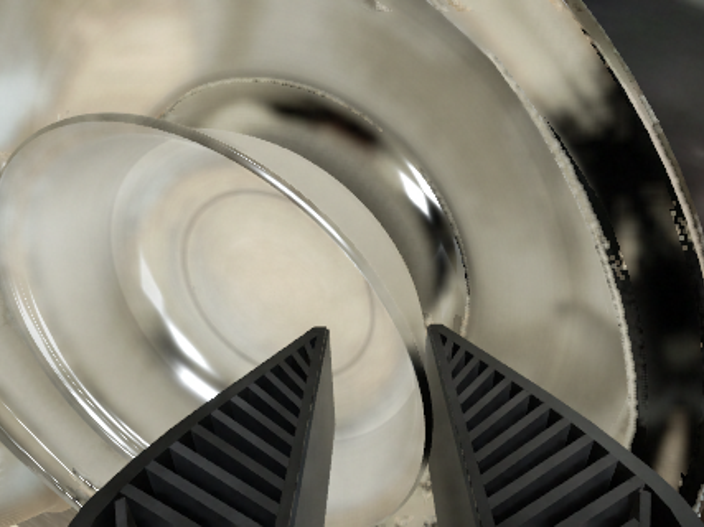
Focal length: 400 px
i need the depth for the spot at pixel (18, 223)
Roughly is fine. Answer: 10 cm
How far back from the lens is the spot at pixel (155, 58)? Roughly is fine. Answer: 10 cm
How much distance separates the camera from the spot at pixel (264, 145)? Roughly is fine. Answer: 8 cm
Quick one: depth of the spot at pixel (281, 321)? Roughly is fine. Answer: 13 cm
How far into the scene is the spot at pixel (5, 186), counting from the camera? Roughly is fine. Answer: 9 cm
